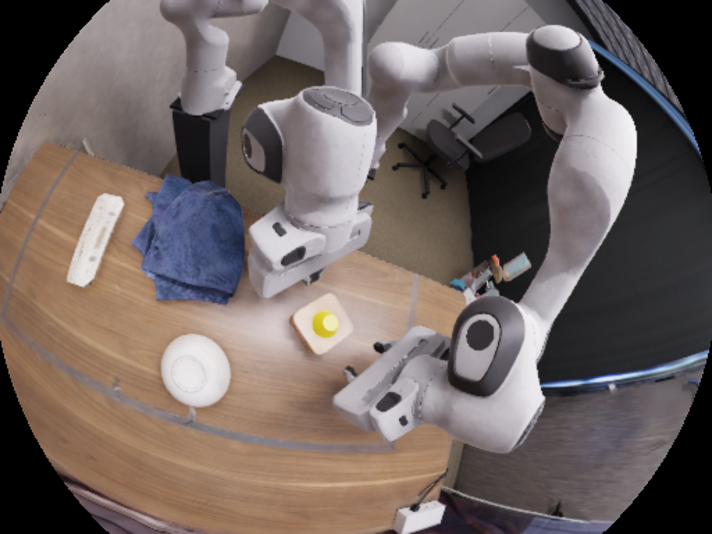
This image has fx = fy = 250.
From the lens, the yellow cup at pixel (324, 330) is about 0.437 m away.
The blue towel at pixel (180, 225) is at a depth of 0.386 m.
As the crow flies, the yellow cup at pixel (324, 330) to the blue towel at pixel (180, 225) is 0.338 m.
Measured from the camera, the farther of pixel (511, 365) and pixel (504, 47) is pixel (504, 47).
The estimated depth of the white bowl at pixel (185, 365) from the camera is 0.321 m.
The image puts pixel (121, 134) at a depth of 0.647 m.
The white bowl at pixel (185, 365) and pixel (121, 134) are 1.121 m apart.
From the viewpoint of this photo, pixel (391, 225) is 1.876 m away.
